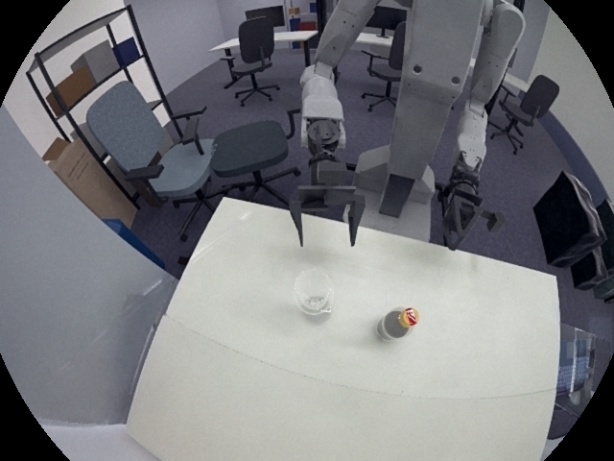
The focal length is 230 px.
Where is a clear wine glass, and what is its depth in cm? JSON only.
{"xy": [311, 298], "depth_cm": 41.8}
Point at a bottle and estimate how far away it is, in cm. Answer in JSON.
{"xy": [390, 321], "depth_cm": 35.8}
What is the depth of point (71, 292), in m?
0.28
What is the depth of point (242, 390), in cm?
39.6
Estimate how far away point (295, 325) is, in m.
0.47
